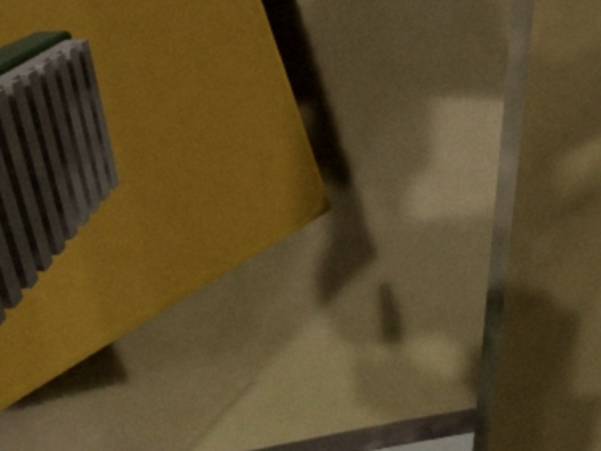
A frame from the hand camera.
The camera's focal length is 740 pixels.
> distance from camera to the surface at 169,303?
10.5 in
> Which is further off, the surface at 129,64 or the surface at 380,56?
the surface at 380,56
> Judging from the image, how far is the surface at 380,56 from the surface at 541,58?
11.7 in
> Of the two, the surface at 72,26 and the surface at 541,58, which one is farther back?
the surface at 72,26
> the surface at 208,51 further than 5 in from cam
yes
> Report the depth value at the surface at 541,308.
4.2 in
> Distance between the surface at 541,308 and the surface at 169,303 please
7.0 in
